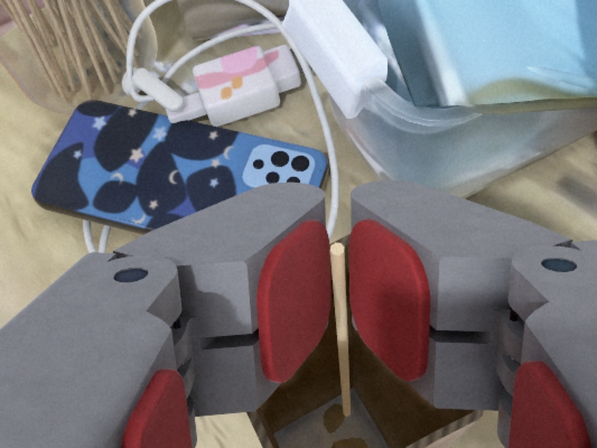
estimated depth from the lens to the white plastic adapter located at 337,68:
325 mm
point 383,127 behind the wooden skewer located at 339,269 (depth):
188 mm
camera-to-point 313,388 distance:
323 mm
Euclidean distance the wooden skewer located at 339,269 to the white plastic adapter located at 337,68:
189 mm
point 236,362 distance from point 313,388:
194 mm
